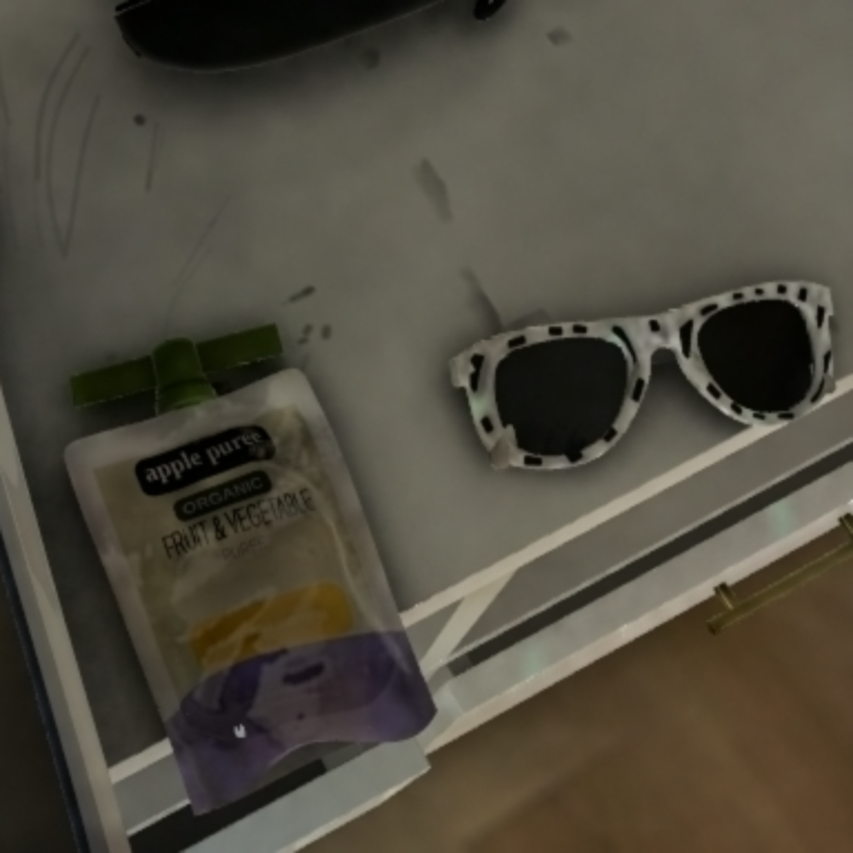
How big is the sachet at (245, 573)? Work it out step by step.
Physical size: about 12.9 cm
Endpoints: (160, 342), (314, 759)
Size in pixels = sqrt((314 - 160)^2 + (759 - 342)^2) = 445 px
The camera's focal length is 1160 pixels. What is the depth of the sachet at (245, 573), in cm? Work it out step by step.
Depth = focal length * physical size / size in pixels = 1160 * 12.9 / 445 = 33.6 cm
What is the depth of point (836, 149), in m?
0.399
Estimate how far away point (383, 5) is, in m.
0.375
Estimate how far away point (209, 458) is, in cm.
33.9
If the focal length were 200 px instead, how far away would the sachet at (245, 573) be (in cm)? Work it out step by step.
Depth = focal length * physical size / size in pixels = 200 * 12.9 / 445 = 5.8 cm
